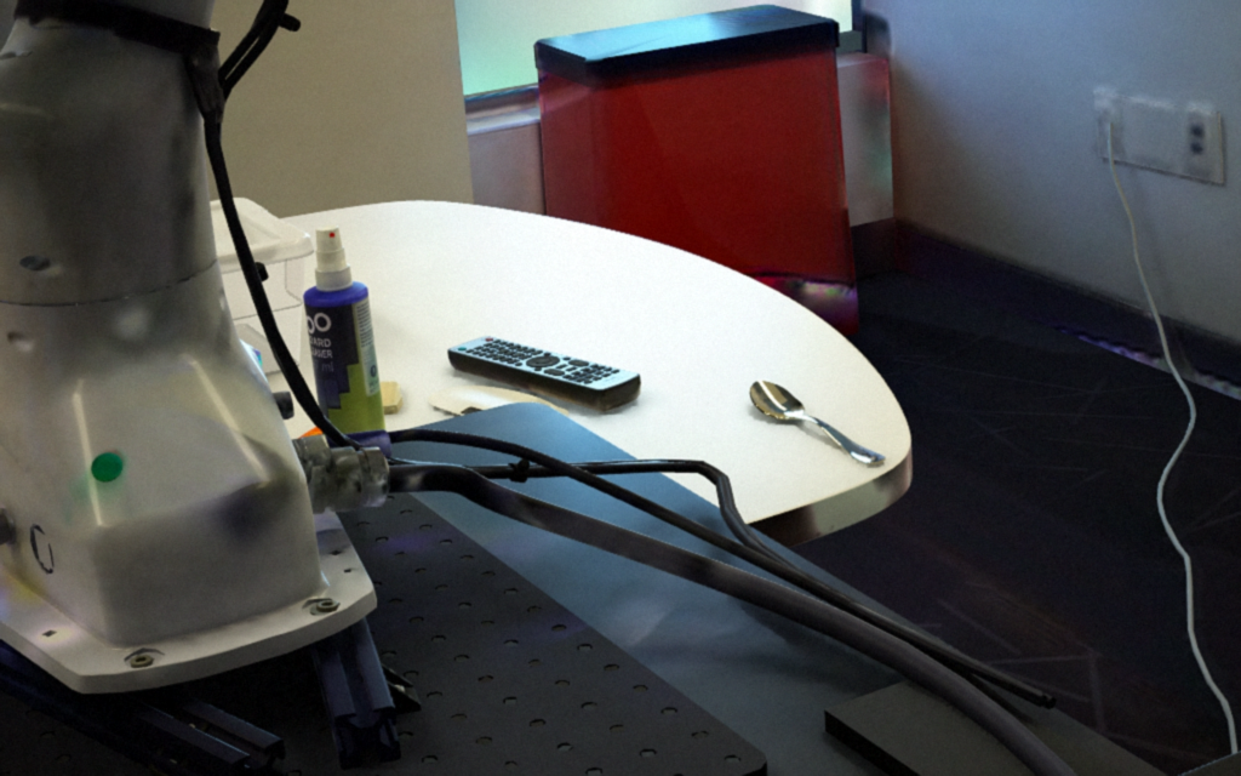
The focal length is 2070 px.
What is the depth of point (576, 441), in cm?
123.8
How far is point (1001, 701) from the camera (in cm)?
87.8
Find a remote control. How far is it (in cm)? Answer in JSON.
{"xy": [510, 357], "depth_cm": 179.0}
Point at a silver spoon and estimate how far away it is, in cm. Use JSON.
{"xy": [772, 398], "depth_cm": 167.7}
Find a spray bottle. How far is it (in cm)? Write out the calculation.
Pixel: (349, 300)
Opposite edges: (310, 344), (374, 336)
Apparent size = sqrt((374 - 310)^2 + (344 - 336)^2) = 64 px
Real size ≈ 5.0 cm
Distance from the camera = focal length * real size / apparent size = 2070 * 5.0 / 64 = 161.7 cm
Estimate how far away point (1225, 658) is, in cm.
278.0
